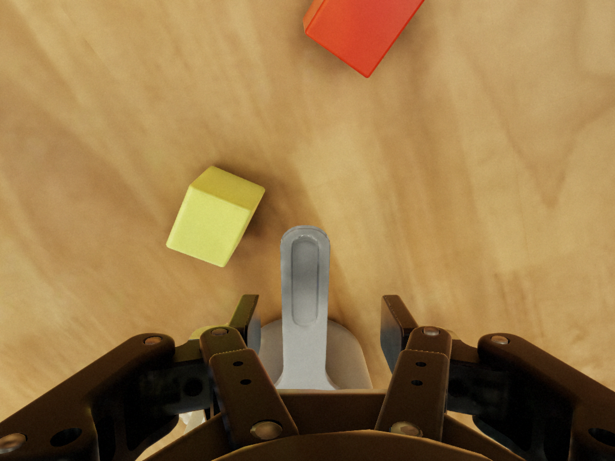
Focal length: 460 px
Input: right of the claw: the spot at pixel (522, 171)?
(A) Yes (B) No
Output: (A) Yes
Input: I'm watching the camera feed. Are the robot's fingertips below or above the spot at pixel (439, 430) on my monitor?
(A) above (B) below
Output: (A) above
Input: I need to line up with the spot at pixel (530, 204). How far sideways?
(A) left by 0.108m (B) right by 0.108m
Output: (B) right by 0.108m
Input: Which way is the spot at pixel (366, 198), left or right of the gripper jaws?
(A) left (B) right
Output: (B) right
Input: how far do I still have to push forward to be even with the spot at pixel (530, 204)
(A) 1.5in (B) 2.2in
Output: (B) 2.2in
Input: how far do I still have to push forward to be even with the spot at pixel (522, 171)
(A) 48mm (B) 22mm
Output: (A) 48mm
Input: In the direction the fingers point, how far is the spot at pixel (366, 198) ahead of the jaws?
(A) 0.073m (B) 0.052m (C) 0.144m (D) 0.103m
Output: (B) 0.052m
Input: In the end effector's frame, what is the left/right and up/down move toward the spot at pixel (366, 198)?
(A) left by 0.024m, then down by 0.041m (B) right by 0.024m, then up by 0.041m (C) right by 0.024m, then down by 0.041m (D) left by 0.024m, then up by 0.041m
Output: (B) right by 0.024m, then up by 0.041m
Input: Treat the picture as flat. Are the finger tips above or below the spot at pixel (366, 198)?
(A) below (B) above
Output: (A) below
